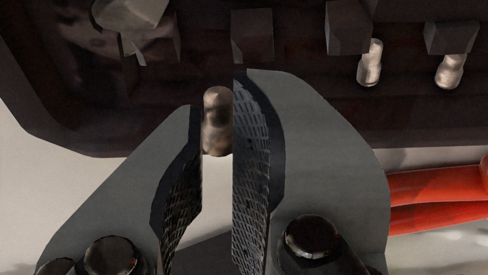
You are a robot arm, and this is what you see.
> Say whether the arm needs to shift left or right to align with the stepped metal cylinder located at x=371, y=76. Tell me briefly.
Right!
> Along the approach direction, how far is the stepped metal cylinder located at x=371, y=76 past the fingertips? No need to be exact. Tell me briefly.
0.04 metres in the pointing direction.
